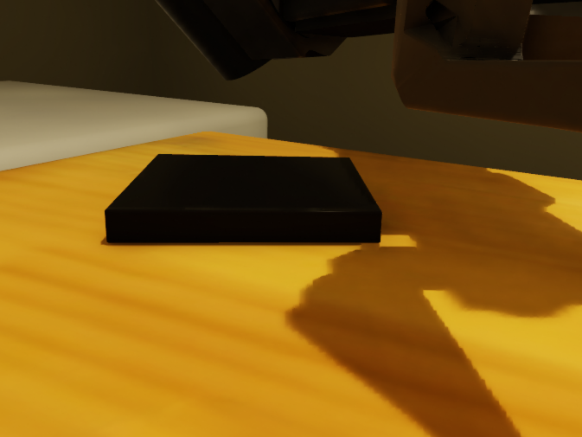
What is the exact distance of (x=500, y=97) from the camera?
93 mm

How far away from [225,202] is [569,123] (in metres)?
0.116

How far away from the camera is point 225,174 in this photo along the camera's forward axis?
0.213 meters

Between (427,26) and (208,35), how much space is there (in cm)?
36.3

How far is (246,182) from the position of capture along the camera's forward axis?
0.203 m

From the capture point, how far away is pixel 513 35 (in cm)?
10.6

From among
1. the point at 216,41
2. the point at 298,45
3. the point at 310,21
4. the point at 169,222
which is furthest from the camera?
the point at 216,41

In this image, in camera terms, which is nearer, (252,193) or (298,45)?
(252,193)

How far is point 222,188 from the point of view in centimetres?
19.5

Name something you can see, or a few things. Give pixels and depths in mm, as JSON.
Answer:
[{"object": "black square slab", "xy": [217, 187], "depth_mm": 196}]

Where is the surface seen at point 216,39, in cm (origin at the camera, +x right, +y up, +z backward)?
(-5.6, 13.7, -45.0)

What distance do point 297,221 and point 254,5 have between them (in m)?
0.234

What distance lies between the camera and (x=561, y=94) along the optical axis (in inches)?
3.16

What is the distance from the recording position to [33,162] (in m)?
1.484

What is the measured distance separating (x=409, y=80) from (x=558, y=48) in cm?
3.6

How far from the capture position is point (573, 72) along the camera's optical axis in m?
0.077

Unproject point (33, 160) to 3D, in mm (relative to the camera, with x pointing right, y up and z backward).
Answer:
(-619, 143, -1484)
